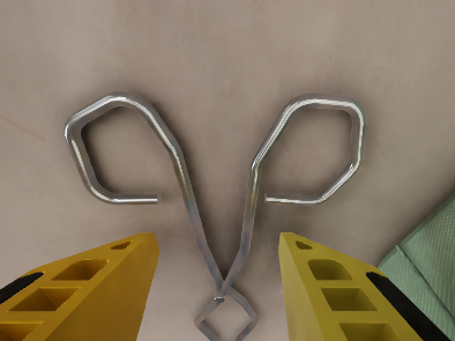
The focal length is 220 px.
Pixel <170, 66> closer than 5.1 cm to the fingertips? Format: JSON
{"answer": false}
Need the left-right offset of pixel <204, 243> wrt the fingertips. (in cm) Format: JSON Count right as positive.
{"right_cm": -0.8}
